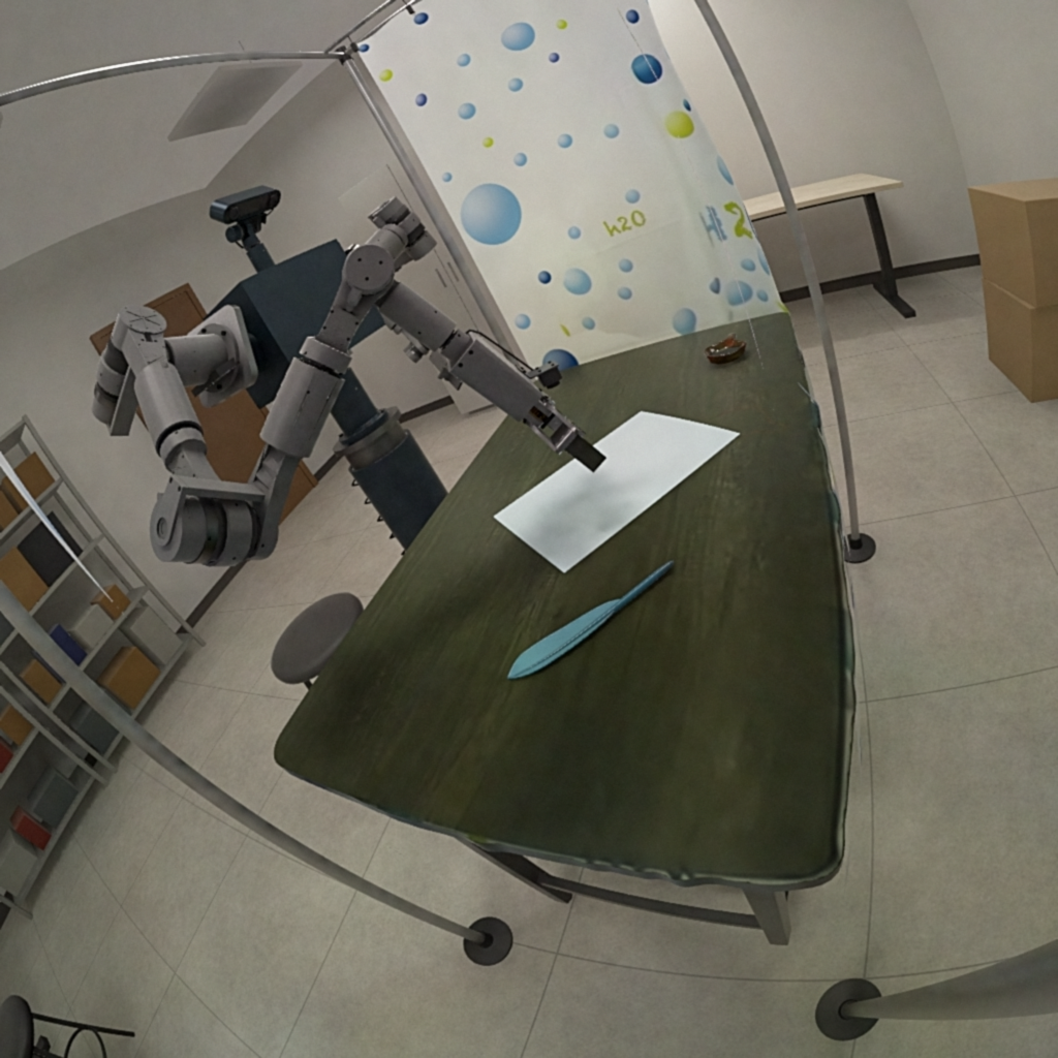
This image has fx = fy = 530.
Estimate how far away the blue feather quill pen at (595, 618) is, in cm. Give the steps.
Physical size ~ 18.9 cm
Edges: (507, 677), (669, 569)
Size in pixels = sqrt((669 - 507)**2 + (677 - 569)**2) = 195 px
Distance = focal length * physical size / size in pixels = 530 * 18.9 / 195 = 51.4 cm
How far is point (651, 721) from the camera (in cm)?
38.6
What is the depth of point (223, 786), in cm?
167.9
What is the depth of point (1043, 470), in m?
1.080
